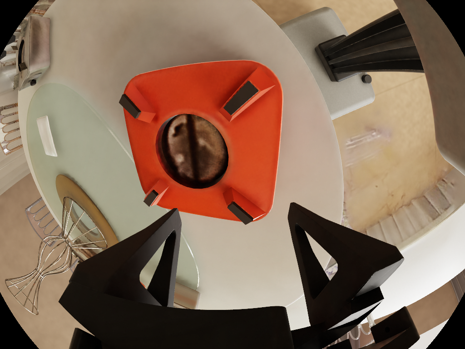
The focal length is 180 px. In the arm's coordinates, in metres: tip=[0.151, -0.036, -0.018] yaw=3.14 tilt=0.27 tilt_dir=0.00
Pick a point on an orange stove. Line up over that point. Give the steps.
Orange stove: at (214, 117)
Going straight down, the gripper lands at: (249, 169)
Gap right in the image ~ -0.030 m
Gap up in the image ~ 0.050 m
Image right, in the arm's axes = (cos(yaw), sin(yaw)) = (cos(3.14), sin(3.14)) = (-1.000, 0.002)
Image up, in the arm's axes = (-sin(yaw), cos(yaw)) = (-0.002, -1.000)
Move = gap right * image right + gap up * image up = -0.030 * (-1.000, 0.002) + 0.050 * (-0.002, -1.000) = (0.030, -0.050) m
New position = tip + move = (0.151, -0.036) + (0.030, -0.050) = (0.181, -0.086) m
Length of the move = sqrt(0.030**2 + (-0.050)**2) = 0.058 m
Lined up to begin with (within 0.02 m)? 0.058 >= 0.02, so no
